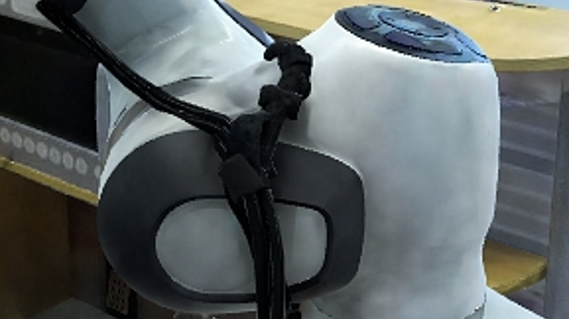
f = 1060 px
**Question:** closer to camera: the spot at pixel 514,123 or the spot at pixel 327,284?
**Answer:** the spot at pixel 327,284

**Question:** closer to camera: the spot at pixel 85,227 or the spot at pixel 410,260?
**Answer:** the spot at pixel 410,260

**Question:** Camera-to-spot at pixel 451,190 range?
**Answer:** 440 mm

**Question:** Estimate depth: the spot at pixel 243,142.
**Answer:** 406 mm

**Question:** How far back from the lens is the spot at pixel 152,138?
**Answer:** 430 mm

